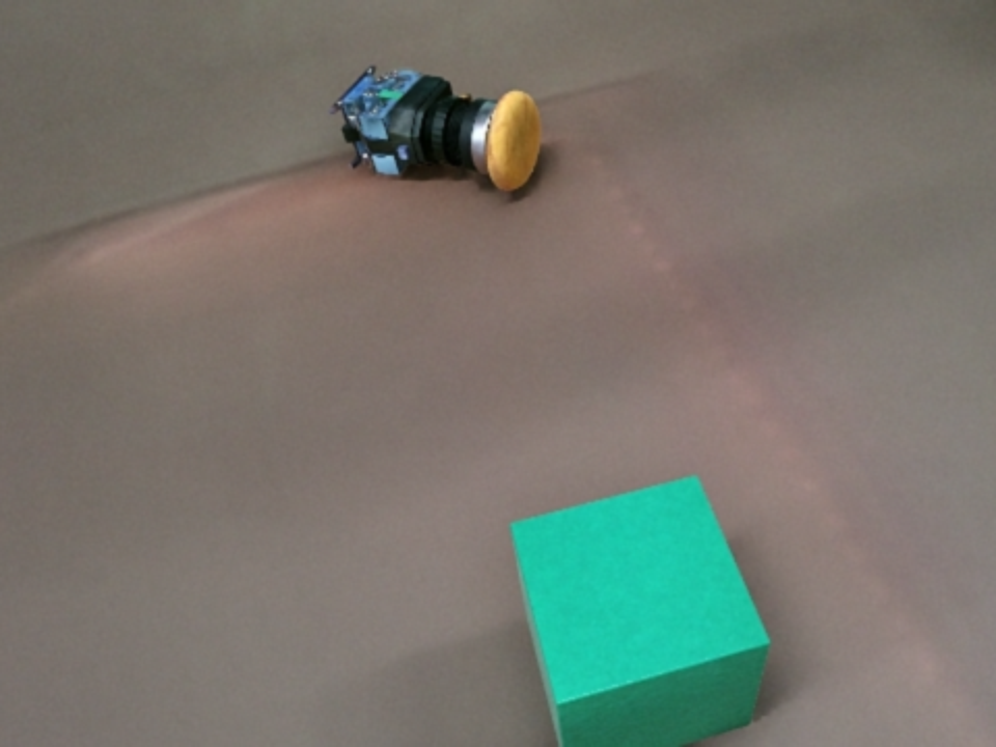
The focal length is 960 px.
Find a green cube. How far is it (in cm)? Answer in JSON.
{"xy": [654, 631], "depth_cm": 21.7}
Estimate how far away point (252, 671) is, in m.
0.27
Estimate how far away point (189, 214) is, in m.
0.39
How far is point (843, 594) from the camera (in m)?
0.28
